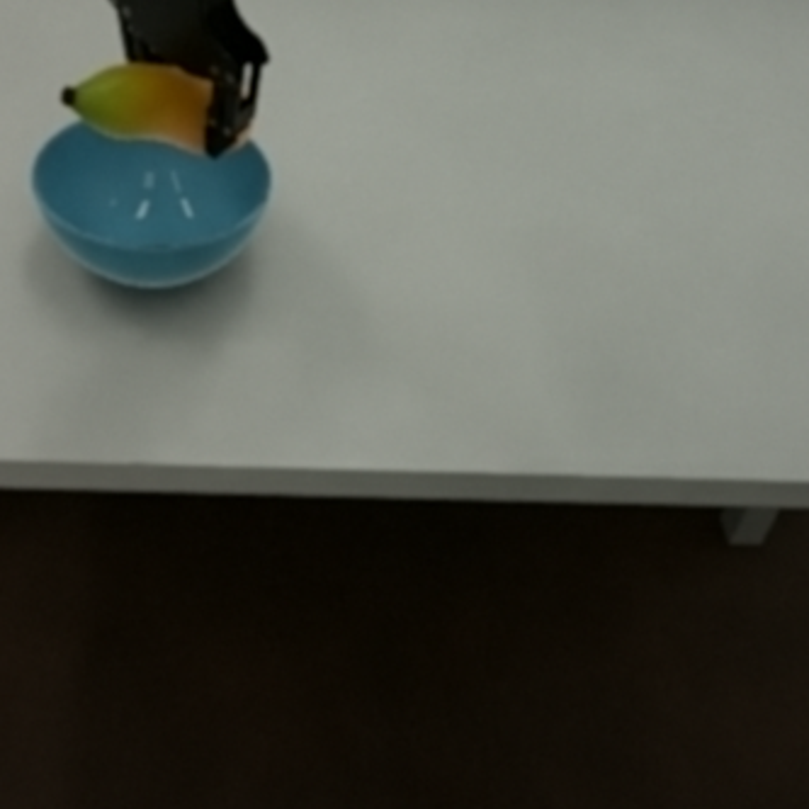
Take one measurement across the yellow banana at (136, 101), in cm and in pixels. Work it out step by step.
True size ≈ 3.7 cm
Edges: (130, 138), (144, 63)
Apparent size = √((144 − 130)² + (138 − 63)²) = 76 px
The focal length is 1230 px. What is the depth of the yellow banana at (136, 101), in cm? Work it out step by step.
Depth = focal length × true size / apparent size = 1230 × 3.7 / 76 = 59.9 cm
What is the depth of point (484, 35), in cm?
104.7
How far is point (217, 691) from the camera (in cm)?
140.7
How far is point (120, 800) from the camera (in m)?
1.304
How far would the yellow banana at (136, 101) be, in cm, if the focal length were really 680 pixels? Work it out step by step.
Depth = focal length × true size / apparent size = 680 × 3.7 / 76 = 33.1 cm
